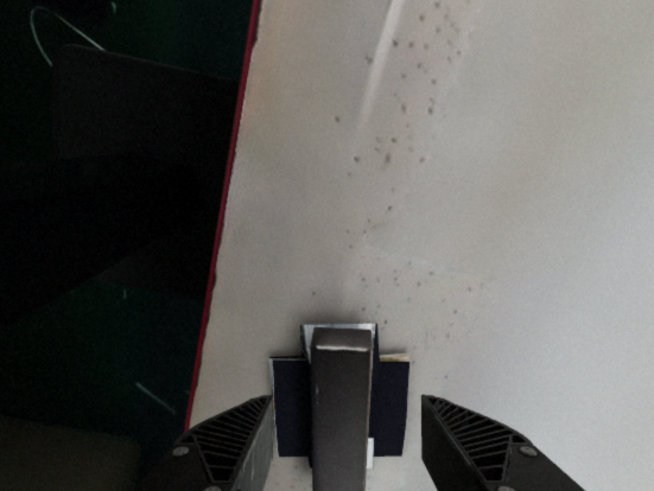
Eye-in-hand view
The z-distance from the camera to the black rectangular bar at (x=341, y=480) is 0.271 m.
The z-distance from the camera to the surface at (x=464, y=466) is 0.101 m.
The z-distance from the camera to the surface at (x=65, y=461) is 1.435 m.
